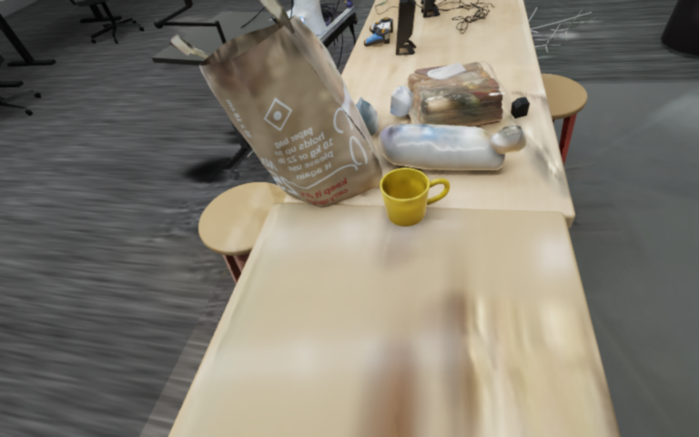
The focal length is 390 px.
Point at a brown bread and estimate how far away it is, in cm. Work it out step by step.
Location: (482, 96)
Endpoints: (390, 100), (507, 91)
Apparent size = √((507 - 390)² + (100 - 91)²) = 117 px
Actual size ≈ 28.0 cm
Distance from the camera = focal length × actual size / apparent size = 390 × 28.0 / 117 = 93.3 cm
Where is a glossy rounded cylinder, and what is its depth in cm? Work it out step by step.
Location: (400, 142)
Endpoints: (380, 145), (522, 148)
Apparent size = √((522 - 380)² + (148 - 145)²) = 142 px
Actual size ≈ 29.7 cm
Distance from the camera = focal length × actual size / apparent size = 390 × 29.7 / 142 = 81.6 cm
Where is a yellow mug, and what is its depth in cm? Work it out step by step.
Location: (410, 202)
Endpoints: (386, 214), (425, 174)
Apparent size = √((425 - 386)² + (214 - 174)²) = 56 px
Actual size ≈ 10.7 cm
Distance from the camera = focal length × actual size / apparent size = 390 × 10.7 / 56 = 74.5 cm
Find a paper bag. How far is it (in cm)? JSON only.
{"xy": [274, 70], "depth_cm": 60.2}
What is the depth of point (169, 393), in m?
1.60
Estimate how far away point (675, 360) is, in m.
1.44
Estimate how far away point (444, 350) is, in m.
0.58
